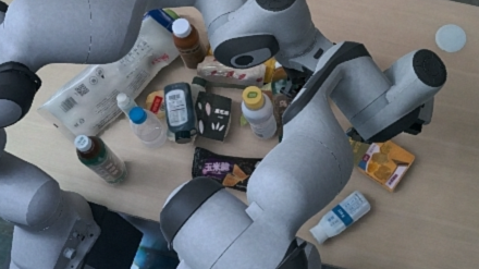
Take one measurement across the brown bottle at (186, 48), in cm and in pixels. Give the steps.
True size ≈ 6.1 cm
Edge pixels: (178, 53), (202, 41)
Size in pixels = √((202 - 178)² + (53 - 41)²) = 27 px
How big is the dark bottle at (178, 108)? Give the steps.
True size ≈ 11.3 cm
Edge pixels: (175, 82), (182, 129)
Size in pixels = √((182 - 175)² + (129 - 82)²) = 48 px
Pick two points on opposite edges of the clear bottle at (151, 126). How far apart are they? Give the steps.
True size ≈ 5.9 cm
Edge pixels: (138, 137), (159, 121)
Size in pixels = √((159 - 138)² + (137 - 121)²) = 26 px
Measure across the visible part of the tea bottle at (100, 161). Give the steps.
True size ≈ 5.9 cm
Edge pixels: (92, 170), (111, 151)
Size in pixels = √((111 - 92)² + (170 - 151)²) = 27 px
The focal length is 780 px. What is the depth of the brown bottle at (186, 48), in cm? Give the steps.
Distance from the camera = focal length × true size / size in pixels = 780 × 6.1 / 27 = 176.2 cm
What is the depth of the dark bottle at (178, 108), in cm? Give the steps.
Distance from the camera = focal length × true size / size in pixels = 780 × 11.3 / 48 = 183.6 cm
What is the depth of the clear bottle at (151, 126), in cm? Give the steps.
Distance from the camera = focal length × true size / size in pixels = 780 × 5.9 / 26 = 177.0 cm
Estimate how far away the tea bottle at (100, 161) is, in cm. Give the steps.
Distance from the camera = focal length × true size / size in pixels = 780 × 5.9 / 27 = 170.4 cm
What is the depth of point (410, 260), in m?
1.69
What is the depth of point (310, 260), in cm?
131.6
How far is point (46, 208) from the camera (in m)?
1.40
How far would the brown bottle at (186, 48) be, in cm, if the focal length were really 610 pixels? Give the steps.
Distance from the camera = focal length × true size / size in pixels = 610 × 6.1 / 27 = 137.8 cm
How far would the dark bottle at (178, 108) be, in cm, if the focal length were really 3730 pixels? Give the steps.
Distance from the camera = focal length × true size / size in pixels = 3730 × 11.3 / 48 = 878.1 cm
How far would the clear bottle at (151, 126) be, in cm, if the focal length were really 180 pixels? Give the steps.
Distance from the camera = focal length × true size / size in pixels = 180 × 5.9 / 26 = 40.8 cm
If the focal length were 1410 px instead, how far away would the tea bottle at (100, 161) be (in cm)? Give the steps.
Distance from the camera = focal length × true size / size in pixels = 1410 × 5.9 / 27 = 308.1 cm
